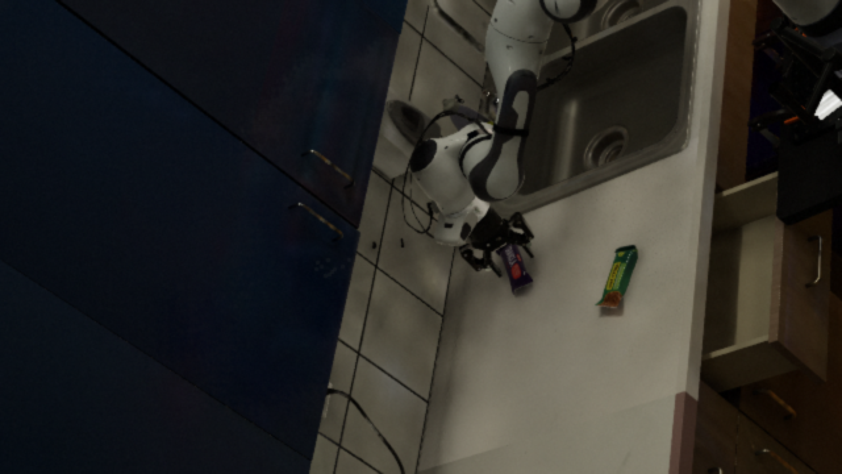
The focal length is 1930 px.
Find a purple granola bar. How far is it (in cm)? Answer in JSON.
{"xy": [511, 252], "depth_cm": 382.4}
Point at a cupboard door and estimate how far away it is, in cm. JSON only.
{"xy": [200, 208], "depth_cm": 293.0}
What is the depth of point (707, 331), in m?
3.59
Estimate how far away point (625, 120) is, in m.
4.05
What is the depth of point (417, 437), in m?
3.72
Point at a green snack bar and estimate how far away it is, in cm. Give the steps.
Location: (625, 270)
Edge pixels: (606, 306), (630, 244)
Size in pixels = sqrt((630 - 606)^2 + (306 - 244)^2) = 66 px
Actual size ≈ 12.7 cm
Distance from the camera = focal length * actual size / size in pixels = 1930 * 12.7 / 66 = 371.4 cm
